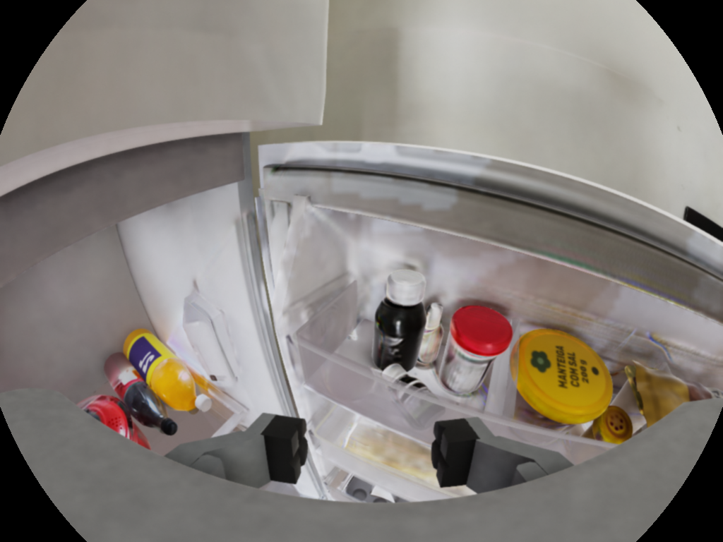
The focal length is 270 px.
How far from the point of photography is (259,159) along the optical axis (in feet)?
0.692

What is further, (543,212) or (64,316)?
(64,316)

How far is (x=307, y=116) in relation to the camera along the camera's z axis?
0.529ft

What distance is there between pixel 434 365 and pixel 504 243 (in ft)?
0.521

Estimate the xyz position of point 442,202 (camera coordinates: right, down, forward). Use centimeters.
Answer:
(4.6, -3.9, 14.3)

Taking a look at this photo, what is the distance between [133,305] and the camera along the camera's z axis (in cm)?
47.3

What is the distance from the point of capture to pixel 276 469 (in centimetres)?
6.1

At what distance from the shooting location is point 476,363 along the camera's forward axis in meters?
0.189

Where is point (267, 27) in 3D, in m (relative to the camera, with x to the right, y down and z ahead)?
(-0.048, -0.126, 0.090)

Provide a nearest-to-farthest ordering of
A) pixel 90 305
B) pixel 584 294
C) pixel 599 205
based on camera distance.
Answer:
pixel 599 205
pixel 584 294
pixel 90 305

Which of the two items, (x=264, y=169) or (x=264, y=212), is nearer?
(x=264, y=169)

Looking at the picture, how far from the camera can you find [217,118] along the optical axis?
8.6 cm

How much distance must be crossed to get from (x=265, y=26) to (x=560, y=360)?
29.8 centimetres

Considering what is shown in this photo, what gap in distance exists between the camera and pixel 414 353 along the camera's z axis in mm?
227

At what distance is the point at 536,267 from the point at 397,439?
10.12 inches

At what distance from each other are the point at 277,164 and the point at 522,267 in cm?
22.1

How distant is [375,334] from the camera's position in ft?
0.754
